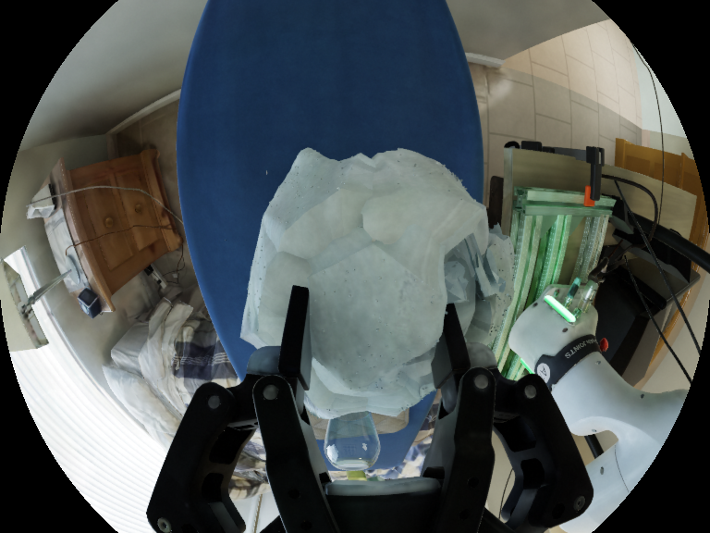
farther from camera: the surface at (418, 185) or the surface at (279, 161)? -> The surface at (279, 161).
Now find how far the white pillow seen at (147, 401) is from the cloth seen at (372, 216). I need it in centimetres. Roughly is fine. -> 125 centimeters.
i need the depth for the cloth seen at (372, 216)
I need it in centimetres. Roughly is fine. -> 8 centimeters.
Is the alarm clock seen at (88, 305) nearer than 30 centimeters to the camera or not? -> No.
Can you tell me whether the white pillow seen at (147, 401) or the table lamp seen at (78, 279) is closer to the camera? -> The table lamp.
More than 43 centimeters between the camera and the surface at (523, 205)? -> No.
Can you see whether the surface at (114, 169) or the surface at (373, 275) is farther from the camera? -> The surface at (114, 169).
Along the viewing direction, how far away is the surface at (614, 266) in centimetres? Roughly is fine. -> 35 centimeters.
